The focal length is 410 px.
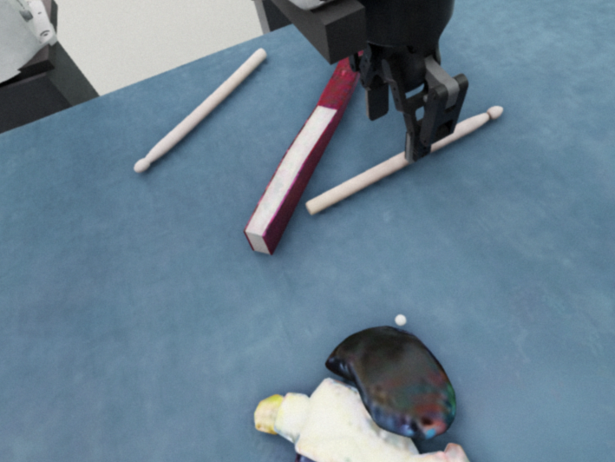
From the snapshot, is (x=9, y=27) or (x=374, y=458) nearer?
(x=374, y=458)

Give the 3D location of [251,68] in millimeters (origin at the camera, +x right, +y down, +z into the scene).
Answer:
(-76, -220, 552)

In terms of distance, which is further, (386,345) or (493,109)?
(493,109)

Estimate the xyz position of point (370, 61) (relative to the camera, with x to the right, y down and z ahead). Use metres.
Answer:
(0.051, -0.137, 0.327)

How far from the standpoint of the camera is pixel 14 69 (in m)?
0.638

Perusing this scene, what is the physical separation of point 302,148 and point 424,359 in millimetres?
253

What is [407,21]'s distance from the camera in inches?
10.11

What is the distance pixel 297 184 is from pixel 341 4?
209 mm

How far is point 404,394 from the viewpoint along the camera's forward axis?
0.268 metres

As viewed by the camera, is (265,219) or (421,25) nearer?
(421,25)

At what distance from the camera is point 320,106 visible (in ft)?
1.574

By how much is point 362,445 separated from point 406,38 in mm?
271

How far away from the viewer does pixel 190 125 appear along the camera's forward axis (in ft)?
1.681

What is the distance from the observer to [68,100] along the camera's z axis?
697mm

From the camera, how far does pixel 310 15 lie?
23.2 cm

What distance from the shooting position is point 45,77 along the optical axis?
25.70 inches

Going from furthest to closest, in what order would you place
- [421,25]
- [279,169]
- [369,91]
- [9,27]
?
[9,27] > [279,169] > [369,91] > [421,25]

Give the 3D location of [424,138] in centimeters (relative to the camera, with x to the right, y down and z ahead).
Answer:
(9.2, -7.3, 31.8)

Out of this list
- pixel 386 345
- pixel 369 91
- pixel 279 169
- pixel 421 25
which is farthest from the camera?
pixel 279 169

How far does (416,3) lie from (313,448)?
0.291m

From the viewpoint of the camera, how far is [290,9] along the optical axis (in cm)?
26.1

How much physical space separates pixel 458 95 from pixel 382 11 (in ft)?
0.252

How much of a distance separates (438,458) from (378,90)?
30.7 cm
